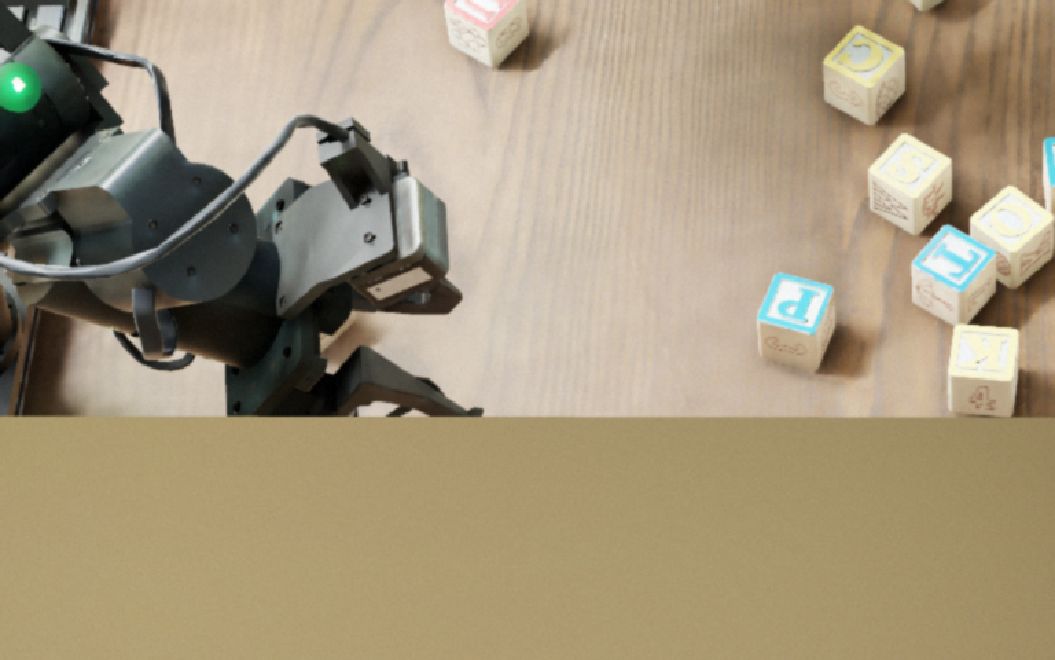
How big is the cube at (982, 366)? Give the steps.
Physical size: about 4.2 cm
Endpoints: (979, 415), (986, 326)
Apparent size = sqrt((986 - 979)^2 + (415 - 326)^2) = 89 px
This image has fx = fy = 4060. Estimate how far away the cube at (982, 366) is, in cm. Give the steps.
Distance from the camera = focal length * physical size / apparent size = 4060 * 4.2 / 89 = 191.6 cm
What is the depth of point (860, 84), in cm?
198.5
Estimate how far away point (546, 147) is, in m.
2.02
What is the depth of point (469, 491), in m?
1.01
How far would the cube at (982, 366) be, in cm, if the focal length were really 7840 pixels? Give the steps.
Distance from the camera = focal length * physical size / apparent size = 7840 * 4.2 / 89 = 370.0 cm
